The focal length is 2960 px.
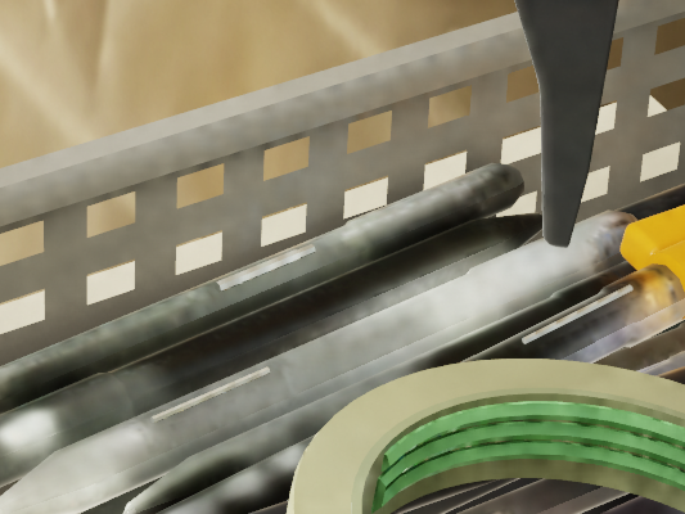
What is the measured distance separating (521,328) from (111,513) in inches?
3.27

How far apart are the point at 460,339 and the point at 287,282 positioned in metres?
0.033

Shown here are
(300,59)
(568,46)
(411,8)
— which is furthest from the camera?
(300,59)

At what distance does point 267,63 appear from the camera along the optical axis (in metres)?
1.060

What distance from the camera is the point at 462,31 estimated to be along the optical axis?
0.560m

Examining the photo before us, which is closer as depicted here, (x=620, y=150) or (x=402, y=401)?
(x=402, y=401)

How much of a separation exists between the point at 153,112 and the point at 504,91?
1.908ft

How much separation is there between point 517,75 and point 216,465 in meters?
0.450

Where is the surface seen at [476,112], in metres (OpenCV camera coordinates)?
(0.026, -0.028, 0.567)

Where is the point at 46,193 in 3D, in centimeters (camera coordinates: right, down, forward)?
(-5.1, -1.1, 51.1)

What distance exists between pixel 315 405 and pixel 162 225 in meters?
0.045

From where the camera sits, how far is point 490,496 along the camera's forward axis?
0.519 metres

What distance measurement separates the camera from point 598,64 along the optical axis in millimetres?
379

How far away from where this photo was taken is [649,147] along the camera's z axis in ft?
1.976

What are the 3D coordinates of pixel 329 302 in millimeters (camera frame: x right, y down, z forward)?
(-2, 8, 536)

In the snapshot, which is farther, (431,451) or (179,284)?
(179,284)

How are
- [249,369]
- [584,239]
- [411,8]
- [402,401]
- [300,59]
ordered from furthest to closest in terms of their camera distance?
1. [300,59]
2. [411,8]
3. [584,239]
4. [249,369]
5. [402,401]

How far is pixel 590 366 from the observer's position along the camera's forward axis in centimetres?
49.4

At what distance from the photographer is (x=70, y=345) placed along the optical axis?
1.700 feet

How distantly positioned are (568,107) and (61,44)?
0.818 m

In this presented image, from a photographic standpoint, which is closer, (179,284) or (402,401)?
(402,401)

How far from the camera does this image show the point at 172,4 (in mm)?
1104

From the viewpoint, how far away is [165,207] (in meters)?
0.531
